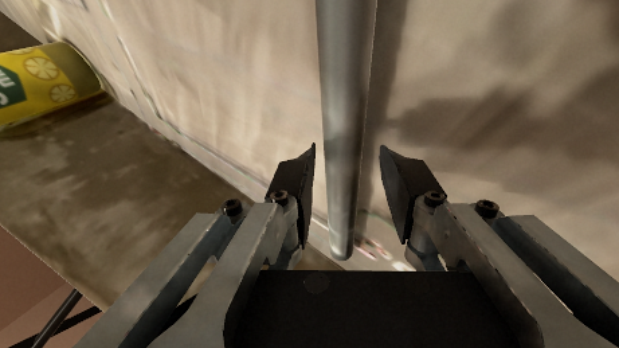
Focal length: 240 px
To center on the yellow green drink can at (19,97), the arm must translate left.
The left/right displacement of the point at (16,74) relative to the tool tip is 13.3 inches left.
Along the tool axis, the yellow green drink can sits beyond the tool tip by 5.3 inches.
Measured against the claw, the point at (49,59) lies left.
